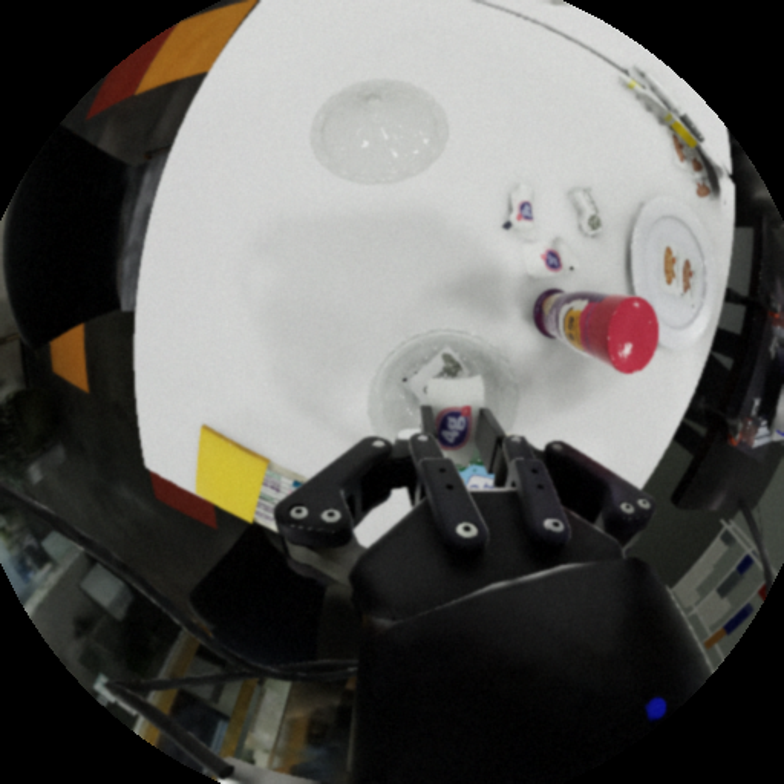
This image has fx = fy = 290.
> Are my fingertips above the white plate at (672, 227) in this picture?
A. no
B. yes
A
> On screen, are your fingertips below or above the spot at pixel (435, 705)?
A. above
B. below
A
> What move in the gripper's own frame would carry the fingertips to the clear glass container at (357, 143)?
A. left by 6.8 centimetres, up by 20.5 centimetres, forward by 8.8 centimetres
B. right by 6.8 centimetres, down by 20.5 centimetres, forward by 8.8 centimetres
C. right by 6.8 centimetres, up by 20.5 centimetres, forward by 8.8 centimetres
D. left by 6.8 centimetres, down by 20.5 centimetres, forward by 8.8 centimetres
A
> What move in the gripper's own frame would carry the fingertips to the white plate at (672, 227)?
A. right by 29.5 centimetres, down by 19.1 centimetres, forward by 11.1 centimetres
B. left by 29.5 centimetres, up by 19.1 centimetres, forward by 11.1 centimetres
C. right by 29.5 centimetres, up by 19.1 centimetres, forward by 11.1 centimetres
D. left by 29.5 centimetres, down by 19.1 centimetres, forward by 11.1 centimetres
C
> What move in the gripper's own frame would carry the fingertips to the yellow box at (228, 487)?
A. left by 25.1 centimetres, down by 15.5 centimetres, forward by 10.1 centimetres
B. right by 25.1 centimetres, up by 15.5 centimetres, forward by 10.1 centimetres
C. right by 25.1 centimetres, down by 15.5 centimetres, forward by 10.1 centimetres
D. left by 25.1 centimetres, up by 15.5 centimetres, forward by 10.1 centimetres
A
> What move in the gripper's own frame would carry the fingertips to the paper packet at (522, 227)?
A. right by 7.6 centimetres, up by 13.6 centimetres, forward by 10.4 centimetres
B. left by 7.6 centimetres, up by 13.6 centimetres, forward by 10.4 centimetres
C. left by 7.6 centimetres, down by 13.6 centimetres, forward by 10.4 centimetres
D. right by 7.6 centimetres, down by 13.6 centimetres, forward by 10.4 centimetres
A
